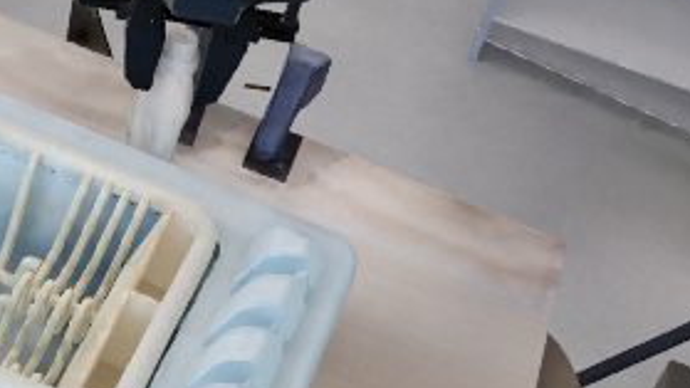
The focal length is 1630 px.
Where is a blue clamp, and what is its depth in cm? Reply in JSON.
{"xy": [310, 75], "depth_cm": 84.1}
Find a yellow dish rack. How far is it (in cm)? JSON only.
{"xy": [127, 329], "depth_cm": 62.3}
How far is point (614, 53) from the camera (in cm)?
227.3
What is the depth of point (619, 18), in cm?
235.6
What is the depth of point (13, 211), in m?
0.666
